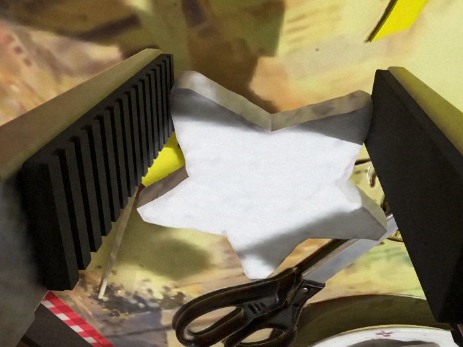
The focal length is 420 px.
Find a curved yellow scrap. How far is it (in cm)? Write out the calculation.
Position in the image: (396, 20)
Opposite edges: (395, 0), (420, 14)
Apparent span = sqrt((420 - 395)^2 + (14 - 0)^2) = 29 px
Physical span: about 1.1 cm
Distance = focal length * physical span / apparent span = 420 * 1.1 / 29 = 15.9 cm
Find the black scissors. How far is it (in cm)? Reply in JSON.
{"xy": [263, 301], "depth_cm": 26.3}
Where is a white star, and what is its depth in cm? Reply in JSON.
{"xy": [289, 201], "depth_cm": 12.5}
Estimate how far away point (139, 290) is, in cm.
28.2
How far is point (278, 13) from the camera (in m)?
0.157
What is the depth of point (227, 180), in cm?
12.1
